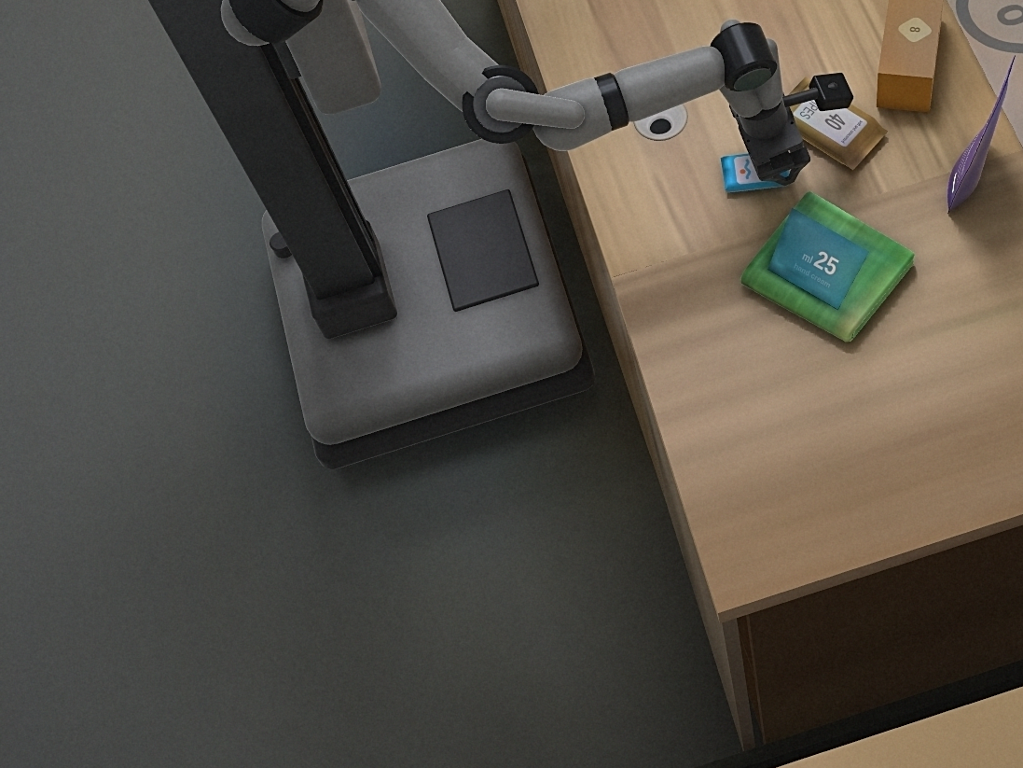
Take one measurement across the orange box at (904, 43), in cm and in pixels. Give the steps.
Real size ≈ 7.0 cm
Edges: (882, 41), (937, 48)
Size in pixels = √((937 - 882)² + (48 - 41)²) = 55 px
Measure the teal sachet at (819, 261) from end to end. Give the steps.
Real size ≈ 10.7 cm
Edges: (779, 238), (853, 280)
Size in pixels = √((853 - 779)² + (280 - 238)²) = 85 px
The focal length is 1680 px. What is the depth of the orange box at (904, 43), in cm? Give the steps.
Depth = focal length × real size / size in pixels = 1680 × 7.0 / 55 = 213.8 cm
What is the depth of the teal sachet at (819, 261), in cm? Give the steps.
Depth = focal length × real size / size in pixels = 1680 × 10.7 / 85 = 211.5 cm
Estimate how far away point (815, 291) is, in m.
2.042
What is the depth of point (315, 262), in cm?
264.9
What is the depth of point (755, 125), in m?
2.028
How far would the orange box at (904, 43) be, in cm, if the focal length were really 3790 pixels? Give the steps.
Depth = focal length × real size / size in pixels = 3790 × 7.0 / 55 = 482.4 cm
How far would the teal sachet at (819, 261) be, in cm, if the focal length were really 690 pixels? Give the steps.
Depth = focal length × real size / size in pixels = 690 × 10.7 / 85 = 86.9 cm
